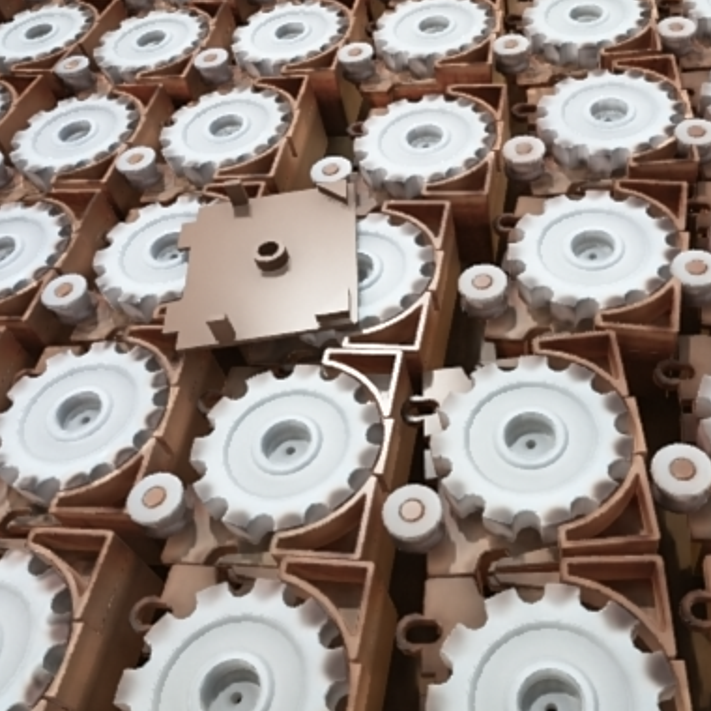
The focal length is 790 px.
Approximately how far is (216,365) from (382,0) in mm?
191

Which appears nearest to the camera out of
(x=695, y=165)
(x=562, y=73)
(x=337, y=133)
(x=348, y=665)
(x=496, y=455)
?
(x=348, y=665)

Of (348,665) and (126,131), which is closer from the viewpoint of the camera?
(348,665)

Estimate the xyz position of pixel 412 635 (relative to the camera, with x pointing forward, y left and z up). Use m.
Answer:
(0.183, -0.014, -0.066)

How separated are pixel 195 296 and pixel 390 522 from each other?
0.297ft

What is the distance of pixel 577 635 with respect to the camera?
0.481 ft

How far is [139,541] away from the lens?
7.84 inches

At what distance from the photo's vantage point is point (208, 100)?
29.3cm

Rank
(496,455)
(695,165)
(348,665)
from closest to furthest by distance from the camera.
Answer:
(348,665) → (496,455) → (695,165)

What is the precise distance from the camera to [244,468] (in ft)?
0.620

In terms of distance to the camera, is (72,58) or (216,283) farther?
(72,58)

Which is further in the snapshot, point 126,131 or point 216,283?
point 126,131

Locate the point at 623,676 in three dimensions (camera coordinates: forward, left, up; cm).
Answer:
(14.0, -5.0, -6.0)

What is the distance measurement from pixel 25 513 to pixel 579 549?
137 millimetres

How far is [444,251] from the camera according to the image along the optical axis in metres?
0.220

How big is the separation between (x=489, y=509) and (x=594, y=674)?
0.040 meters

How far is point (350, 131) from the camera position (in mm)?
279

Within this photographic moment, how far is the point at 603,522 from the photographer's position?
0.164m

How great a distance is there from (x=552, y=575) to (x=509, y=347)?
0.068 metres

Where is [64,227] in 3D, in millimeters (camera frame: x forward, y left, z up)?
(262, 90, 40)

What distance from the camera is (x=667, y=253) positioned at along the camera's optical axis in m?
0.201

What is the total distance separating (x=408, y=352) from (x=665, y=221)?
0.080 meters

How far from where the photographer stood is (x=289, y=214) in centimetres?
23.8
